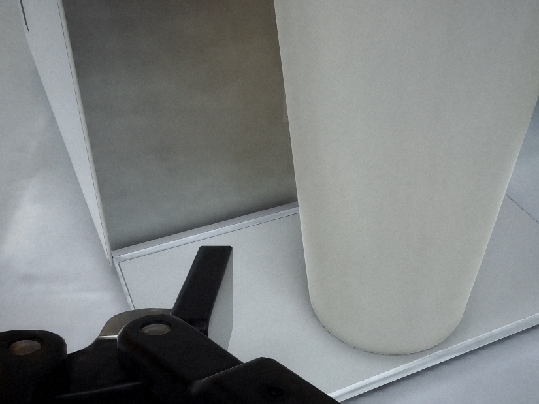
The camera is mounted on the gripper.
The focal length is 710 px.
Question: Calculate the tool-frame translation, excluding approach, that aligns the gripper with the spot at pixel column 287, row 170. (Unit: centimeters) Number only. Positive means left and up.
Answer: [3.2, -1.4]

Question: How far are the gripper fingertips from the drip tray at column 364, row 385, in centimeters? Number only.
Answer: 8.5

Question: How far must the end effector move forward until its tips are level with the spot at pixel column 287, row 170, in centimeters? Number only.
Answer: 13.9

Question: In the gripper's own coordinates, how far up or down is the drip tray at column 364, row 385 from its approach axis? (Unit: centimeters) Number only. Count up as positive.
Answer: -6.6

